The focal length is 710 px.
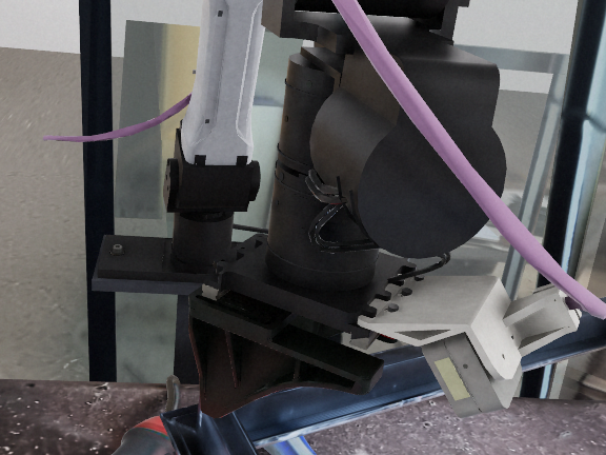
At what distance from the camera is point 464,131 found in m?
0.25

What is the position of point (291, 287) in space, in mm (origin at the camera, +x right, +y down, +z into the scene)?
(-5, 29, 343)

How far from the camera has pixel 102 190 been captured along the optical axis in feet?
4.78

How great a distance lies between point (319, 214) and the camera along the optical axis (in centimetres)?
31.9

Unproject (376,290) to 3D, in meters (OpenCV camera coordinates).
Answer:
(0.036, 0.031, 0.351)

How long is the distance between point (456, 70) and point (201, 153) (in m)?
0.42

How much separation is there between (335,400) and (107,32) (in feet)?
3.47

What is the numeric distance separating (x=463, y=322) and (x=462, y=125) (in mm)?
97

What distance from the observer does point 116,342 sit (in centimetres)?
155.1

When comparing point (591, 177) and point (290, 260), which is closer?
point (290, 260)

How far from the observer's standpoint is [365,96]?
0.26m

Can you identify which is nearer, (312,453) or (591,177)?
(312,453)

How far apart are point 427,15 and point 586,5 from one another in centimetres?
133.3

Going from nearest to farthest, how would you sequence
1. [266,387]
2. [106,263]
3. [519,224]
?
[519,224]
[266,387]
[106,263]

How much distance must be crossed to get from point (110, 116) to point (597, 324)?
3.417 feet

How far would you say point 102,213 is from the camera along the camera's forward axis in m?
1.47

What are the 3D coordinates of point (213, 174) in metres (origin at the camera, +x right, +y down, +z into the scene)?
(-0.083, -0.049, 0.650)

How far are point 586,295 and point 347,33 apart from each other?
0.13 metres

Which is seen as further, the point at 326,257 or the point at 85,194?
the point at 85,194

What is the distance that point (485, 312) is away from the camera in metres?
0.32

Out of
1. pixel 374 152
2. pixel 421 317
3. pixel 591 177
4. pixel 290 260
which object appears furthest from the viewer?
pixel 591 177

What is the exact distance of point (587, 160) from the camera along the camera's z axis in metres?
1.58

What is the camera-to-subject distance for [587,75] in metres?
1.53
